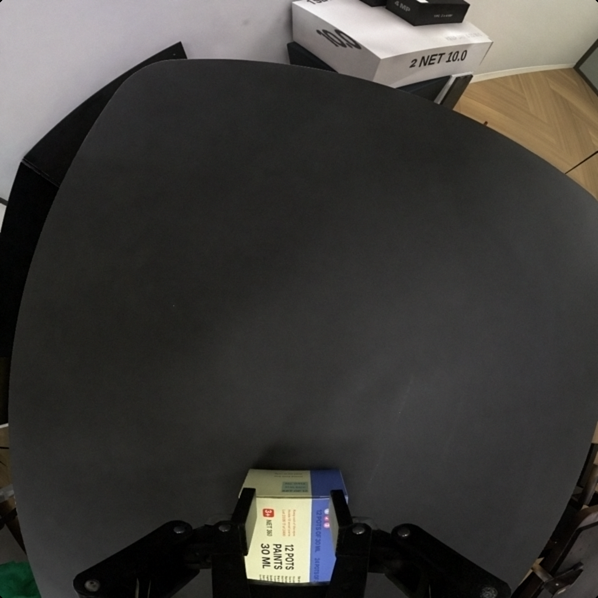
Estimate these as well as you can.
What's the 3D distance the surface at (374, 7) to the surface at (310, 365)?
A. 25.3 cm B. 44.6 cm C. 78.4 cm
C
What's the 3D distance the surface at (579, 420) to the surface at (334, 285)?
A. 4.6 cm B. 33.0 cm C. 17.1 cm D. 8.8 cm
B
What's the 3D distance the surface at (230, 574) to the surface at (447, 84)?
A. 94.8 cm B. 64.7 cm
A
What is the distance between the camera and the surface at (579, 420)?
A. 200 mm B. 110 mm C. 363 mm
A
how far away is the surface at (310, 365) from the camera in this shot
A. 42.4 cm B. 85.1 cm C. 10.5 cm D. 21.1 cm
D
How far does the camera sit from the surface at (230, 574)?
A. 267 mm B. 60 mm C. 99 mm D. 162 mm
B
